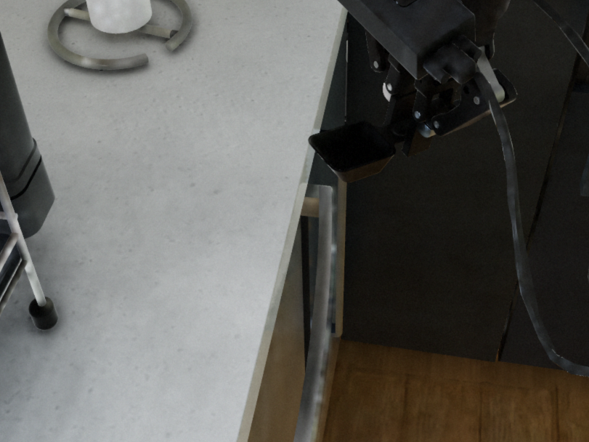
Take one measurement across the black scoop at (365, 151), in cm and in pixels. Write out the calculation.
Real size ≈ 4.1 cm
Edge pixels: (356, 121), (373, 174)
Size in pixels = √((373 - 356)² + (174 - 121)²) = 56 px
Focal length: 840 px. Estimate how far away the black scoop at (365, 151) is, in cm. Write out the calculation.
Distance from the camera = focal length · real size / size in pixels = 840 · 4.1 / 56 = 61.5 cm
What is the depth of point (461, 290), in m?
1.349
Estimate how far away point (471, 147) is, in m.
1.130
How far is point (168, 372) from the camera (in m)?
0.553
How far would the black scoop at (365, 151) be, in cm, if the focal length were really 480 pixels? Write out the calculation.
Distance from the camera = focal length · real size / size in pixels = 480 · 4.1 / 56 = 35.1 cm
